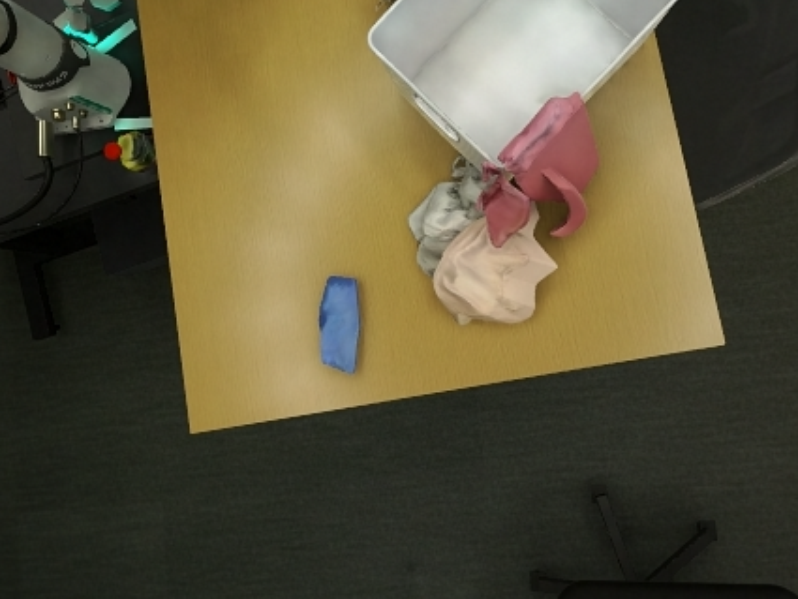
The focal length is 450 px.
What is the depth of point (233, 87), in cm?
81.5
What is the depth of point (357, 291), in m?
0.768
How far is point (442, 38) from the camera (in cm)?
76.2
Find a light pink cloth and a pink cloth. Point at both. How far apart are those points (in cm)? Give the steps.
Light pink cloth: at (483, 284), depth ~ 68.5 cm
Pink cloth: at (554, 141), depth ~ 60.8 cm
Gap across the image ~ 21.7 cm
Depth gap = 68.5 - 60.8 = 7.7 cm
Straight-line distance = sqrt(gap across the image**2 + depth gap**2) = sqrt(21.7**2 + 7.7**2) = 23.0 cm
